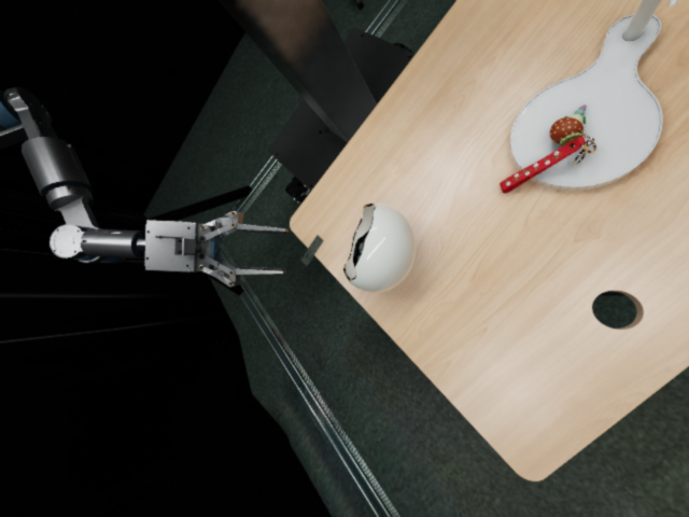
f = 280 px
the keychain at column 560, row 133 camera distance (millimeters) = 378
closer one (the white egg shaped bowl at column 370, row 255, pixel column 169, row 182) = white egg shaped bowl at column 370, row 255
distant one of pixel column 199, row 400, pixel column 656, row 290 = pixel column 199, row 400
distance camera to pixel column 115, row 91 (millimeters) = 1611
